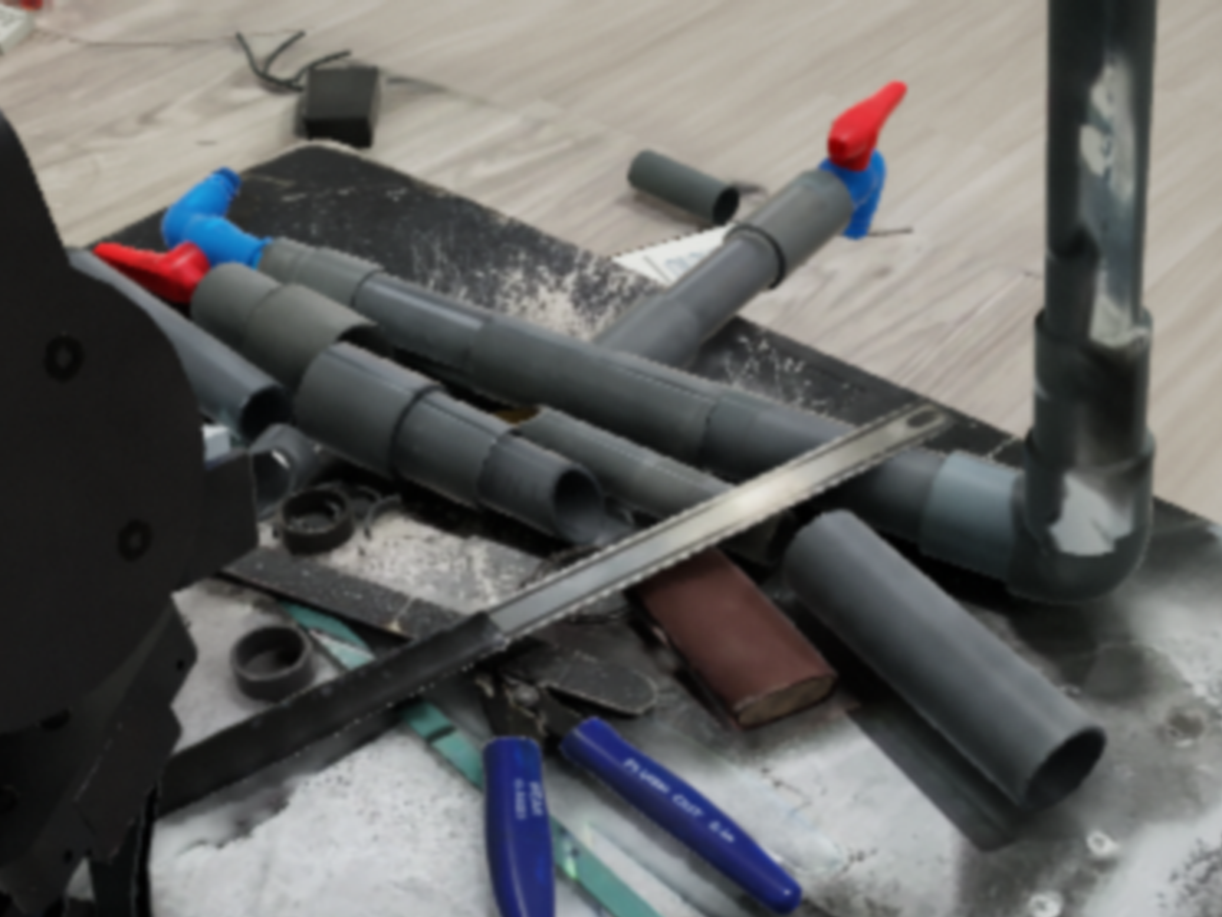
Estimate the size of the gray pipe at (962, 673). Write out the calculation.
True size ≈ 12.2 cm
Edges: (805, 526), (1080, 785)
Size in pixels = √((1080 - 805)² + (785 - 526)²) = 378 px
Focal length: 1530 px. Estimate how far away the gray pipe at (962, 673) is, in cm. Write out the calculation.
Depth = focal length × true size / size in pixels = 1530 × 12.2 / 378 = 49.4 cm
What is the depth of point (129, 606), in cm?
19.6
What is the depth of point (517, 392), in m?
0.598
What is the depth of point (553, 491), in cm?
54.4
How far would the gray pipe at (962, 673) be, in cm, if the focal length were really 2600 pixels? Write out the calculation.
Depth = focal length × true size / size in pixels = 2600 × 12.2 / 378 = 83.9 cm
